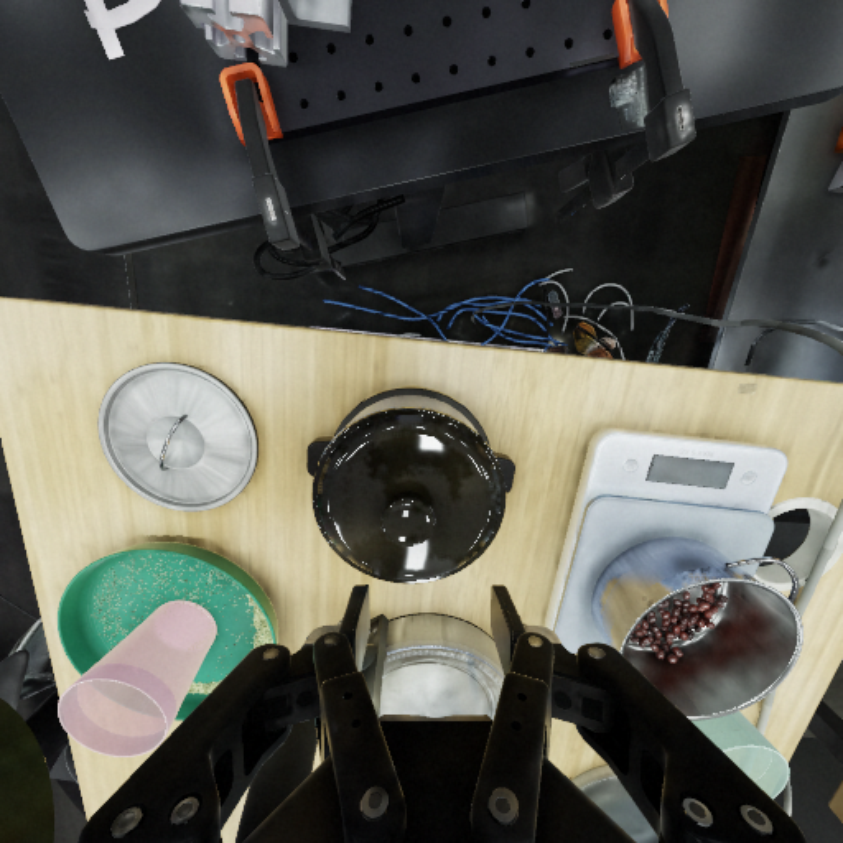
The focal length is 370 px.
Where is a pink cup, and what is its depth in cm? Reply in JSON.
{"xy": [104, 718], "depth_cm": 28.2}
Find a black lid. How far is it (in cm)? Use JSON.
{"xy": [397, 473], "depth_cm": 21.6}
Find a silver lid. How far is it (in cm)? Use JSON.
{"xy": [167, 430], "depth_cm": 28.4}
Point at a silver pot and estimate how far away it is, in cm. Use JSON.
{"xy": [753, 667], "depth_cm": 26.8}
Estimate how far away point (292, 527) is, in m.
0.314
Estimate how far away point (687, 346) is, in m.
1.059
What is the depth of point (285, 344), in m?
0.272
